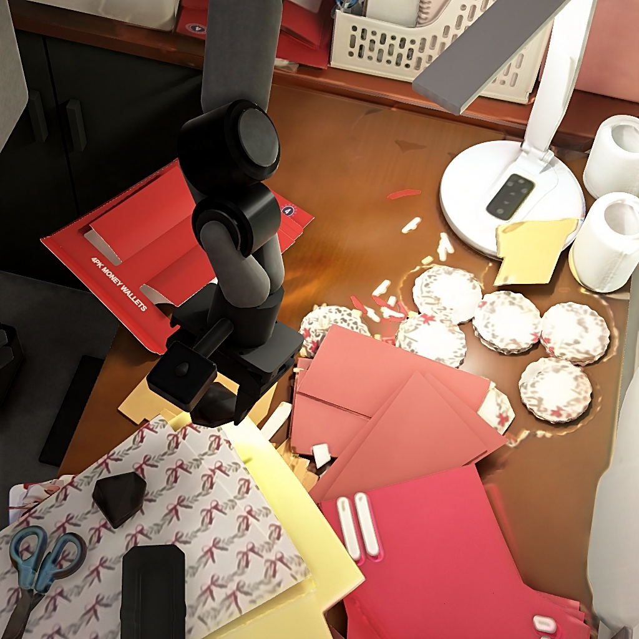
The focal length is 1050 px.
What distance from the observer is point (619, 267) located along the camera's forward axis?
117.0cm

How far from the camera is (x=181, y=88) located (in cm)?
143.0

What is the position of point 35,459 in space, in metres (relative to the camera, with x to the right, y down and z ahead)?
(-0.442, 0.218, 1.638)

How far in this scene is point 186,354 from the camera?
83.8cm

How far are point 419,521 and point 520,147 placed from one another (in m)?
0.51

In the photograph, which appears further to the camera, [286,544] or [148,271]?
[148,271]

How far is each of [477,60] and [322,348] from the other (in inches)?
15.24

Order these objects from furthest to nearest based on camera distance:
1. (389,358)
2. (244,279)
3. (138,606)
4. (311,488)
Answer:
(389,358) > (311,488) > (138,606) > (244,279)

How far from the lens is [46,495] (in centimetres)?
99.0

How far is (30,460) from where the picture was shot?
5.369 ft

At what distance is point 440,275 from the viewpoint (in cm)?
121.0

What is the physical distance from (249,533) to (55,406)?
82.0 cm

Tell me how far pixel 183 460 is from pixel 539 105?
560 mm

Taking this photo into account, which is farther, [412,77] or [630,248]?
[412,77]

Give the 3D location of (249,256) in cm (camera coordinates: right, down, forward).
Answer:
(-5.6, -5.1, 84.5)

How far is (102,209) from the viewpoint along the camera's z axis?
1.21 meters

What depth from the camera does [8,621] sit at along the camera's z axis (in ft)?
2.98
